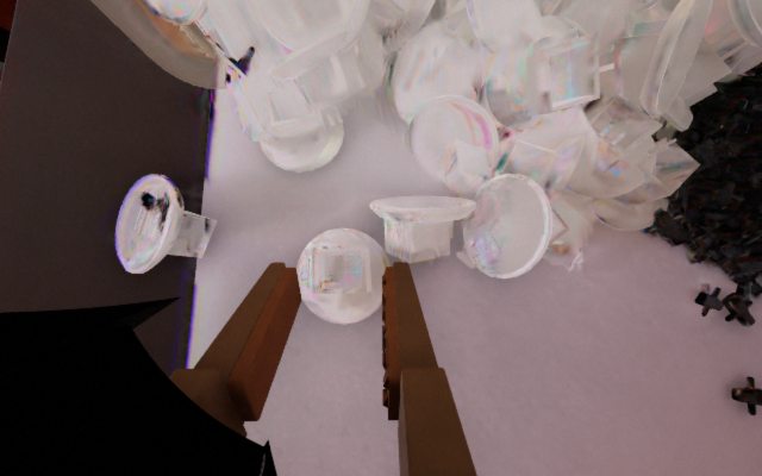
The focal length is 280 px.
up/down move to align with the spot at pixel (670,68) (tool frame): Up: 5.4 centimeters.
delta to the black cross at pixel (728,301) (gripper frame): Right: 13.2 centimeters, down: 1.6 centimeters, forward: 1.0 centimeters.
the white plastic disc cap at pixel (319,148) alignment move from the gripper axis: Left: 1.2 centimeters, up: 2.8 centimeters.
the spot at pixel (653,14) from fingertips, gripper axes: Right: 9.8 centimeters, up: 6.9 centimeters, forward: 4.8 centimeters.
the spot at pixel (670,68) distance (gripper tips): 12.3 centimeters.
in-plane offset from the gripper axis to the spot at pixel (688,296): Right: 12.2 centimeters, down: 1.7 centimeters.
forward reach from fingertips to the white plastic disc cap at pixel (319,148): 4.5 centimeters.
